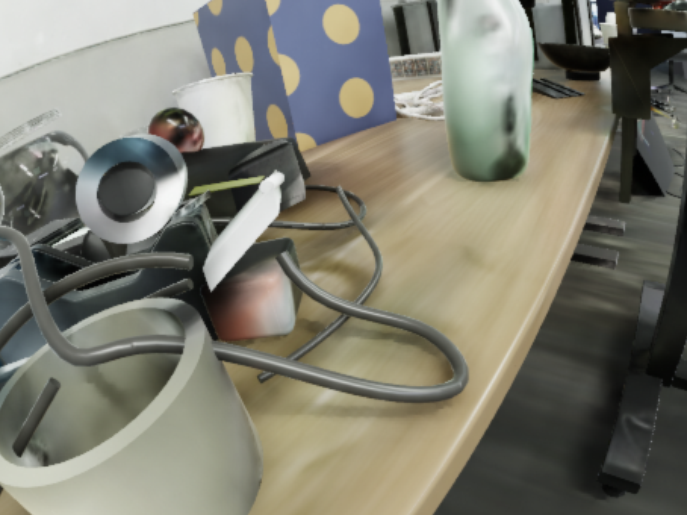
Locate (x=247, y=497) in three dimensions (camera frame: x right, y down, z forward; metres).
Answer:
(-0.029, 0.073, 0.118)

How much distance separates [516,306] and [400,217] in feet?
0.408

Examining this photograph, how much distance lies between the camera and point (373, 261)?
0.247m

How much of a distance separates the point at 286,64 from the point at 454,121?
0.838 ft

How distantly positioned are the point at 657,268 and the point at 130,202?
1.444 metres

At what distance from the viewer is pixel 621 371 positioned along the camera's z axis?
839 mm

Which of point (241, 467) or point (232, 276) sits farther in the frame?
point (232, 276)

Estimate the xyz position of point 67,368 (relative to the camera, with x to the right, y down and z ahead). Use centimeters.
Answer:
(-10.3, 4.0, 13.7)

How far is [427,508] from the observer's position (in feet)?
0.397

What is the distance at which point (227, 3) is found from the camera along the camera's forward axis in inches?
19.95

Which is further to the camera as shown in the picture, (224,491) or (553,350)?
(553,350)

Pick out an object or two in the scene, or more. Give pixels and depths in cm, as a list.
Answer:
- bottle (491,53): 27.2 cm

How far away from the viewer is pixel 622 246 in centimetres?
128.4

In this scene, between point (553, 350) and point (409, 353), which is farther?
point (553, 350)

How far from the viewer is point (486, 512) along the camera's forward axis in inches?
25.20

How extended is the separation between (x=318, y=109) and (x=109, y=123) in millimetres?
352

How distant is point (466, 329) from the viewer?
0.589 ft

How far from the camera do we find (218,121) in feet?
1.382
